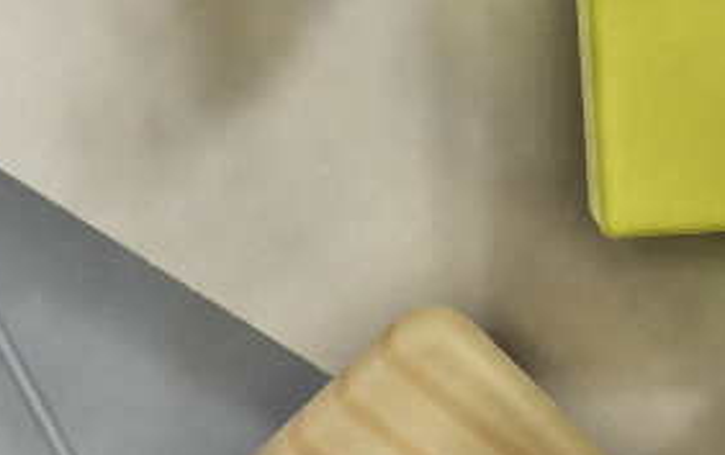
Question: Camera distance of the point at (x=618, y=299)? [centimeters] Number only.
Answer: 18.2

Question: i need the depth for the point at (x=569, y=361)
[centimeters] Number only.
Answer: 18.4

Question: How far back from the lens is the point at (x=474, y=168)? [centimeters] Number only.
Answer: 18.0

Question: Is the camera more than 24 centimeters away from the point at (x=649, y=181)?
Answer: no

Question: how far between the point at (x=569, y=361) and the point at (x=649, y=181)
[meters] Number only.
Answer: 0.026

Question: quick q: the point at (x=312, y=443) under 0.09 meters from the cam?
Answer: no

